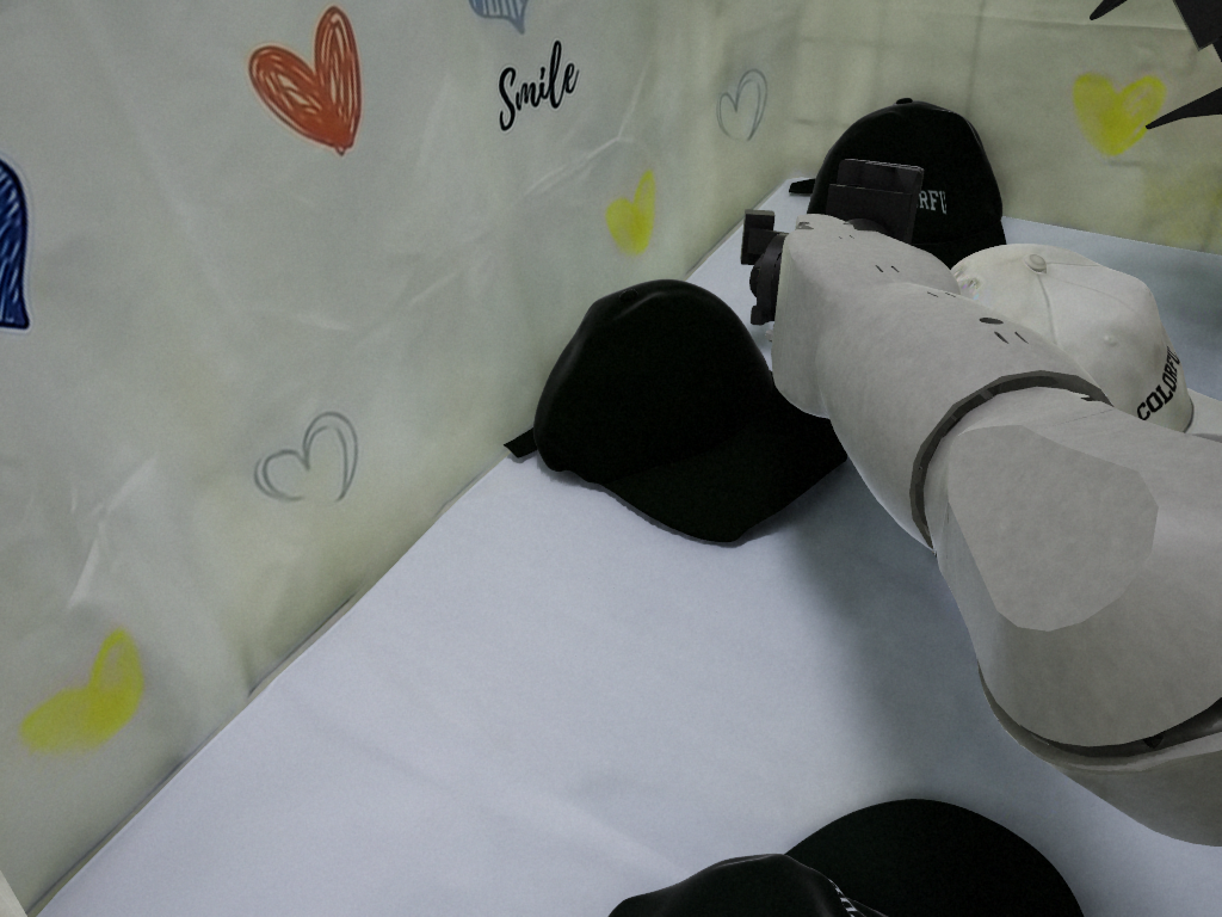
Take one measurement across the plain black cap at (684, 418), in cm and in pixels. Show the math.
Real size ~ 22.3 cm
Endpoints: (567, 345), (803, 493)
Size in the image = sqrt((803 - 567)**2 + (493 - 345)**2) = 279 px
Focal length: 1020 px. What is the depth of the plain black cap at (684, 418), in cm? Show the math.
Depth = focal length * real size / size in the image = 1020 * 22.3 / 279 = 81.5 cm
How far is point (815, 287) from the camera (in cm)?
57.0
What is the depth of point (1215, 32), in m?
0.623
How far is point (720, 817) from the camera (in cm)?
59.4
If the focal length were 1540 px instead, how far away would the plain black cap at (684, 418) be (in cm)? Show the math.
Depth = focal length * real size / size in the image = 1540 * 22.3 / 279 = 123.1 cm
